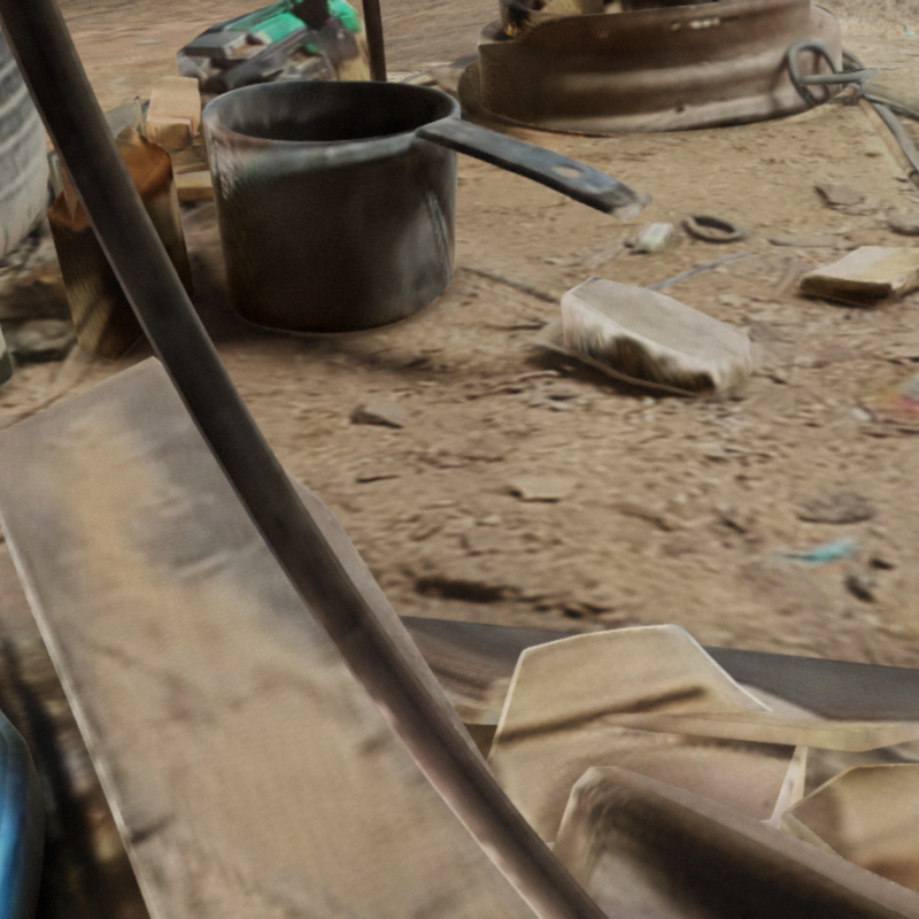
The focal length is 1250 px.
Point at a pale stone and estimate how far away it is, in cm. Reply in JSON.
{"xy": [627, 323], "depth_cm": 50.4}
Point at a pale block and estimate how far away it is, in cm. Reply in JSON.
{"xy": [857, 273], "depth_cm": 56.1}
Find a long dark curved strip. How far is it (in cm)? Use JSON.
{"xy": [488, 808], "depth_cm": 14.1}
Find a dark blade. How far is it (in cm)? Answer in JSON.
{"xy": [851, 715], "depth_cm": 23.5}
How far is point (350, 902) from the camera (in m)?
0.199
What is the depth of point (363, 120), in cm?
66.1
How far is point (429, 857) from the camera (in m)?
0.202
